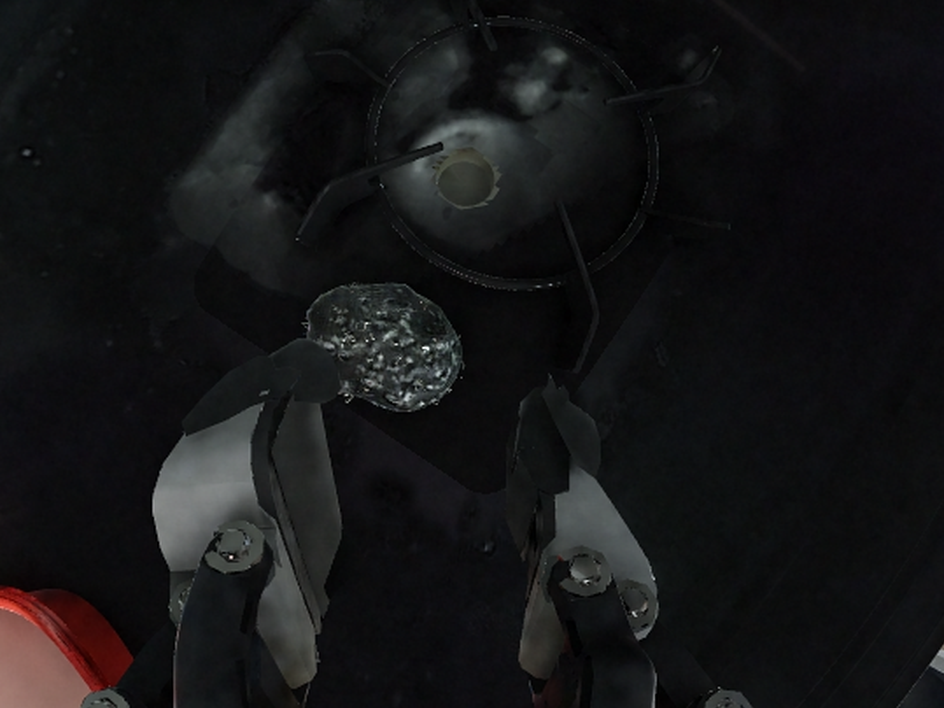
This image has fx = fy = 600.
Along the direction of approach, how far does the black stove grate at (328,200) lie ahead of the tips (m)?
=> About 0.136 metres along the axis.
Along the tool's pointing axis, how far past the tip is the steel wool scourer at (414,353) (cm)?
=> Looks like 8.7 centimetres.
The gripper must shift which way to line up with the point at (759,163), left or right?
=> It's right for the point at (759,163).
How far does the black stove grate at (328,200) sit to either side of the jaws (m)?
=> Probably 0.039 metres left.
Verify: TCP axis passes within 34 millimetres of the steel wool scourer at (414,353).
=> No
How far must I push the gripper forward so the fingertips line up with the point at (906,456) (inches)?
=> It's 0.9 inches.
